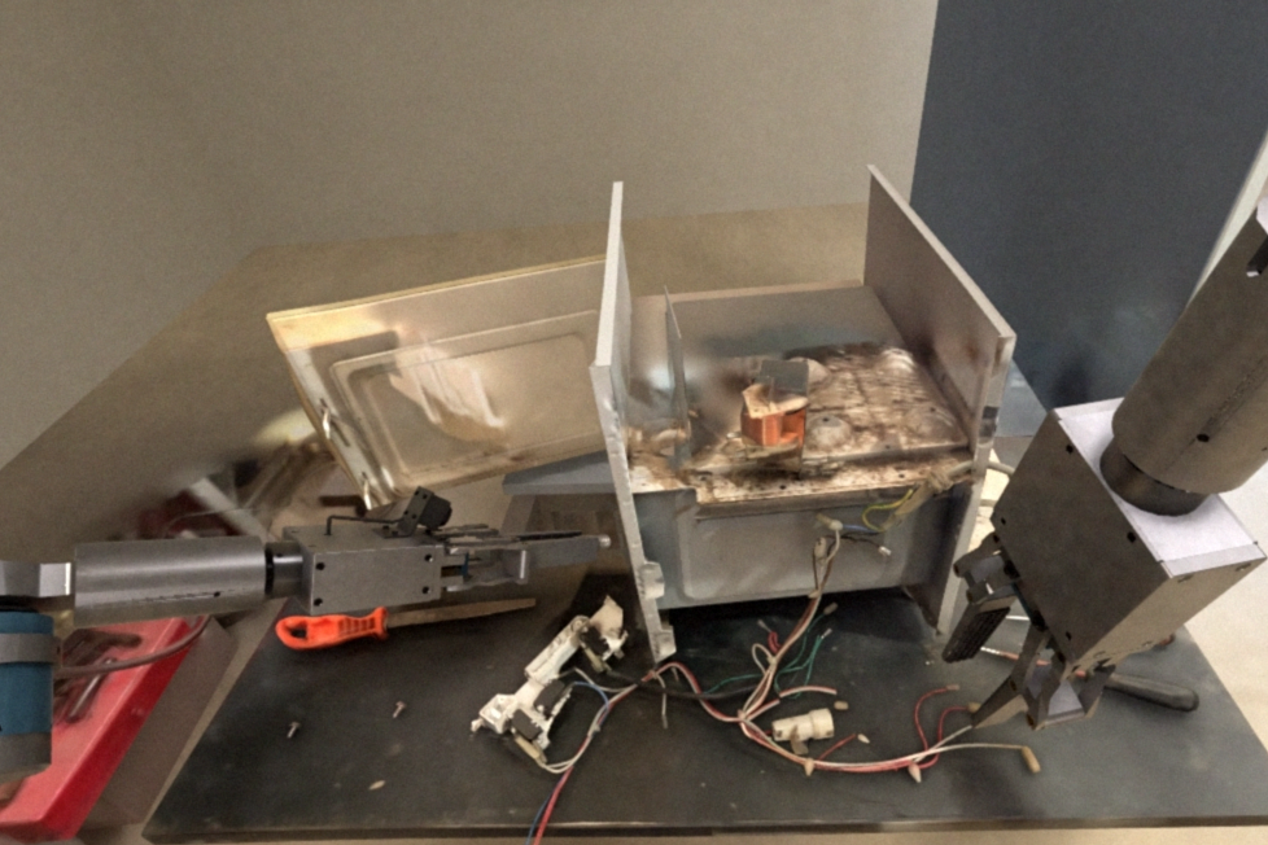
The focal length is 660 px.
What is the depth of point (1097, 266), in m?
1.438
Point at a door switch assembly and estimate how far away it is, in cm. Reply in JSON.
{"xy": [541, 699], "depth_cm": 55.0}
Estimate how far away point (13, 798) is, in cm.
109.4
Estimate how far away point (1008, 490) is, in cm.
31.5
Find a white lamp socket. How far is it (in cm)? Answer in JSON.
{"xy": [792, 726], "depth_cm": 53.2}
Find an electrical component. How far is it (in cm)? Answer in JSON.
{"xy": [768, 436], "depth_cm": 42.0}
